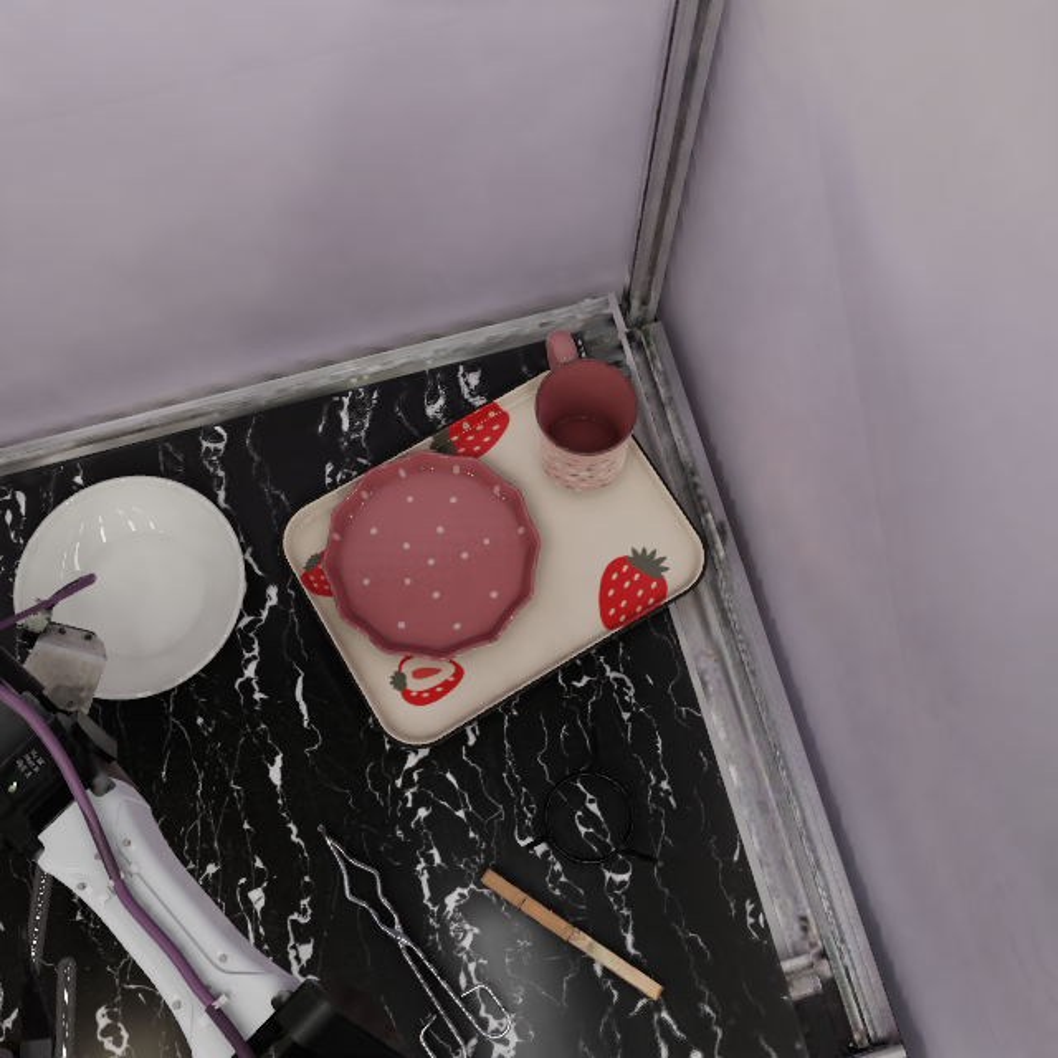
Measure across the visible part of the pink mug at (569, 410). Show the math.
Real size: about 9.1 cm
Edge pixels: (534, 403), (636, 423)
Apparent size = sqrt((636 - 534)^2 + (423 - 403)^2) = 104 px
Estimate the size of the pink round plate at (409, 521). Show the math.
Real size: about 19.6 cm
Edge pixels: (327, 539), (535, 571)
Apparent size = sqrt((535 - 327)^2 + (571 - 539)^2) = 210 px
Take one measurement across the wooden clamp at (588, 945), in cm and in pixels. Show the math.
Real size: about 17.8 cm
Edge pixels: (483, 876), (659, 993)
Apparent size = sqrt((659 - 483)^2 + (993 - 876)^2) = 211 px
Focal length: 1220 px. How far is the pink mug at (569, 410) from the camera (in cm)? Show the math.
Distance from the camera = focal length * real size / apparent size = 1220 * 9.1 / 104 = 106.8 cm
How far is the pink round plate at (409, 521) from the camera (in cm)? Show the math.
Distance from the camera = focal length * real size / apparent size = 1220 * 19.6 / 210 = 113.9 cm
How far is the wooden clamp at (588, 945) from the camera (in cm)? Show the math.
Distance from the camera = focal length * real size / apparent size = 1220 * 17.8 / 211 = 102.9 cm
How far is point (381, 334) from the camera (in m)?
1.250
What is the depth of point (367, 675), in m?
1.118
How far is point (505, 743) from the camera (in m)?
1.104
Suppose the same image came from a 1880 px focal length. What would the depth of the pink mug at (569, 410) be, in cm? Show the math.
Distance from the camera = focal length * real size / apparent size = 1880 * 9.1 / 104 = 164.5 cm
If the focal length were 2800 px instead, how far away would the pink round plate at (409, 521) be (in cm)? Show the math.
Distance from the camera = focal length * real size / apparent size = 2800 * 19.6 / 210 = 261.3 cm
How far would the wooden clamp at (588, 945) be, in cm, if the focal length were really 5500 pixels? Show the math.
Distance from the camera = focal length * real size / apparent size = 5500 * 17.8 / 211 = 464.0 cm
